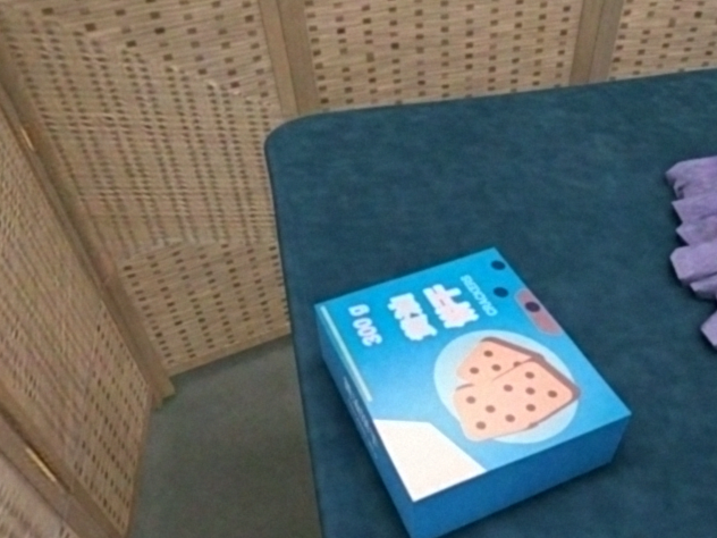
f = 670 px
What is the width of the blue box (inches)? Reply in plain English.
From the image, the width of the blue box is estimated at 5.7 in.

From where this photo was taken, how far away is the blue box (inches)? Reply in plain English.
In this image, the depth of the blue box is roughly 15.4 in.

